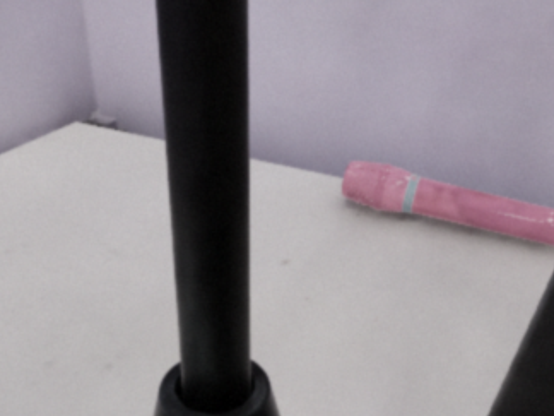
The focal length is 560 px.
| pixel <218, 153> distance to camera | 0.071 meters. |
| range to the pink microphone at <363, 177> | 0.536 meters. |
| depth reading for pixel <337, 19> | 0.611 meters. |
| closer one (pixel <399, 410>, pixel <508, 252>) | Pixel <399, 410>. |
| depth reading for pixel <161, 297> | 0.423 meters. |
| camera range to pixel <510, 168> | 0.604 meters. |
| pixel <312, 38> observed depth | 0.631 meters. |
